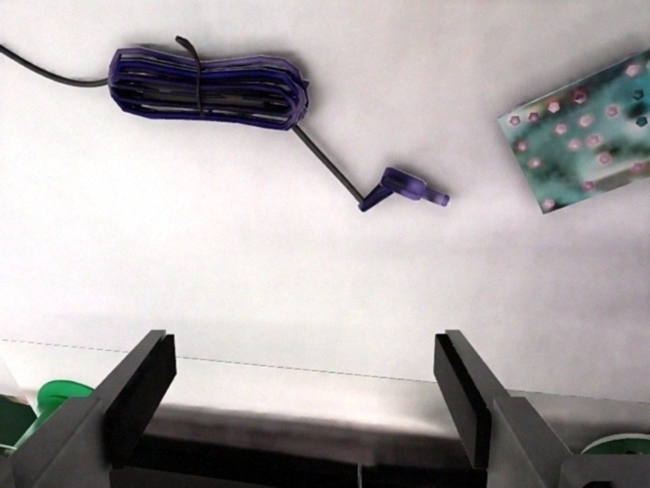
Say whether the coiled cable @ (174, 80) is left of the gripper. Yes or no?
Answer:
Yes.
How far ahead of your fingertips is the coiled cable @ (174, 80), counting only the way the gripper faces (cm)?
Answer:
Looks like 8.7 cm.
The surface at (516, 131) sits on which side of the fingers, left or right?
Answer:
Going by the photo, right.
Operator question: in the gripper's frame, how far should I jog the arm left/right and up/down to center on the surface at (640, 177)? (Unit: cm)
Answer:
Move the gripper 11.5 cm right and 4.4 cm up.
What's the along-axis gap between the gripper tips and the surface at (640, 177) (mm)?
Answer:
About 47 mm.
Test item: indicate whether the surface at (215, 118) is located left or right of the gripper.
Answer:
Should be left.
